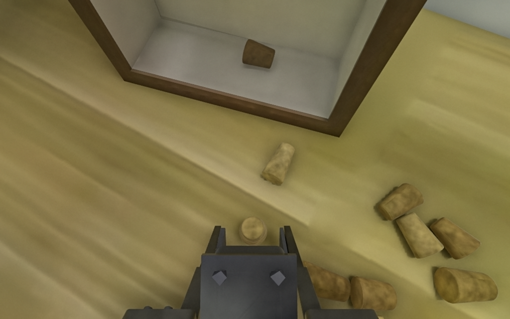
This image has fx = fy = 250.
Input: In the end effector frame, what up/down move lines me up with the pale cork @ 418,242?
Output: 16 mm down
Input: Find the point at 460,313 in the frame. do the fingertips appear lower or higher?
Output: higher
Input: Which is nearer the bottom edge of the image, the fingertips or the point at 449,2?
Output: the fingertips
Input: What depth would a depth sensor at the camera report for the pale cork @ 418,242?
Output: 188 mm
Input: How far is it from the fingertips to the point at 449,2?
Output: 326 mm
